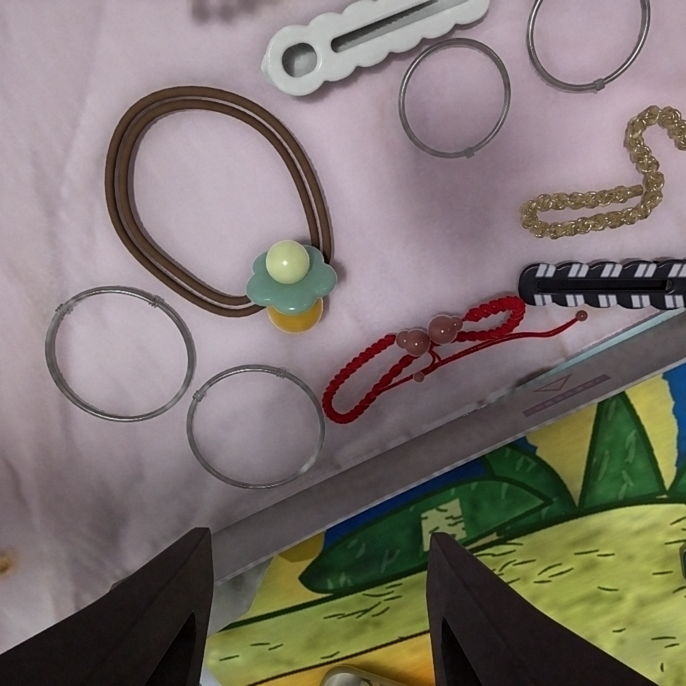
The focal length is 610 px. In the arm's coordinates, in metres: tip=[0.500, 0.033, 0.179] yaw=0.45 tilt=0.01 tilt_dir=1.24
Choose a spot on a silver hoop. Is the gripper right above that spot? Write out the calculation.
Silver hoop: pixel (532, 51)
Where the gripper would land: (324, 365)
Offset right in the picture ≈ 0.053 m
Offset up in the picture ≈ 0.092 m
Picture right, in the arm's axes = (cos(yaw), sin(yaw)) = (cos(0.45), sin(0.45)) = (0.900, 0.435)
Picture up, in the arm's axes = (-sin(yaw), cos(yaw)) = (-0.435, 0.900)
Move = offset right * picture right + offset up * picture up = 0.053 * (0.900, 0.435) + 0.092 * (-0.435, 0.900) = (0.008, 0.106) m
Goal = tip + move = (0.500, 0.033) + (0.008, 0.106) = (0.508, 0.139) m
Distance to move = sqrt(0.008^2 + 0.106^2) = 0.106 m
Lined up (within 0.02 m)? 0.106 >= 0.02, so no
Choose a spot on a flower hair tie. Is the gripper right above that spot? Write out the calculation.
Flower hair tie: pixel (296, 307)
Where the gripper would land: (324, 365)
Offset right in the picture ≈ -0.008 m
Offset up in the picture ≈ 0.028 m
Picture right, in the arm's axes = (cos(yaw), sin(yaw)) = (cos(0.45), sin(0.45)) = (0.900, 0.435)
Picture up, in the arm's axes = (-sin(yaw), cos(yaw)) = (-0.435, 0.900)
Move = offset right * picture right + offset up * picture up = -0.008 * (0.900, 0.435) + 0.028 * (-0.435, 0.900) = (-0.019, 0.022) m
Goal = tip + move = (0.500, 0.033) + (-0.019, 0.022) = (0.481, 0.055) m
Distance to move = sqrt((-0.019)^2 + 0.022^2) = 0.029 m
Lined up (within 0.02 m)? 0.029 >= 0.02, so no
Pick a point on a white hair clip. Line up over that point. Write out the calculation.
White hair clip: pixel (328, 58)
Where the gripper would land: (324, 365)
Offset right in the picture ≈ 0.000 m
Offset up in the picture ≈ 0.089 m
Picture right, in the arm's axes = (cos(yaw), sin(yaw)) = (cos(0.45), sin(0.45)) = (0.900, 0.435)
Picture up, in the arm's axes = (-sin(yaw), cos(yaw)) = (-0.435, 0.900)
Move = offset right * picture right + offset up * picture up = 0.000 * (0.900, 0.435) + 0.089 * (-0.435, 0.900) = (-0.039, 0.080) m
Goal = tip + move = (0.500, 0.033) + (-0.039, 0.080) = (0.461, 0.113) m
Distance to move = sqrt((-0.039)^2 + 0.080^2) = 0.089 m
Lined up already (within 0.02 m)? 0.089 >= 0.02, so no
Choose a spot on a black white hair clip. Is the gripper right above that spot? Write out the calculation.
Black white hair clip: pixel (567, 282)
Where the gripper would land: (324, 365)
Offset right in the picture ≈ 0.073 m
Offset up in the picture ≈ 0.029 m
Picture right, in the arm's axes = (cos(yaw), sin(yaw)) = (cos(0.45), sin(0.45)) = (0.900, 0.435)
Picture up, in the arm's axes = (-sin(yaw), cos(yaw)) = (-0.435, 0.900)
Move = offset right * picture right + offset up * picture up = 0.073 * (0.900, 0.435) + 0.029 * (-0.435, 0.900) = (0.053, 0.058) m
Goal = tip + move = (0.500, 0.033) + (0.053, 0.058) = (0.553, 0.091) m
Distance to move = sqrt(0.053^2 + 0.058^2) = 0.079 m
Lined up (within 0.02 m)? 0.079 >= 0.02, so no
